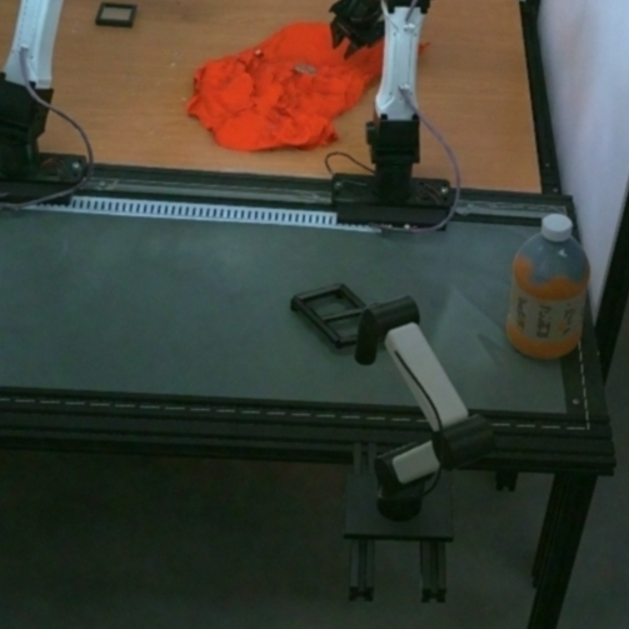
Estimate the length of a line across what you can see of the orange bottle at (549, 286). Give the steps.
True size ≈ 10.7 cm
Edges: (512, 282), (586, 290)
Size in the image = √((586 - 512)² + (290 - 282)²) = 74 px
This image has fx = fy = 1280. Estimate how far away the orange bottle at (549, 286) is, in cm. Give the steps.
Distance from the camera = focal length × true size / size in the image = 1280 × 10.7 / 74 = 185.1 cm
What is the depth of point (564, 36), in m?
2.47
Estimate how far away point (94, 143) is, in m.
2.19
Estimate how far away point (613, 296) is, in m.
2.02
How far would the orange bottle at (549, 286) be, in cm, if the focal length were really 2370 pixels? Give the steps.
Distance from the camera = focal length × true size / size in the image = 2370 × 10.7 / 74 = 342.7 cm
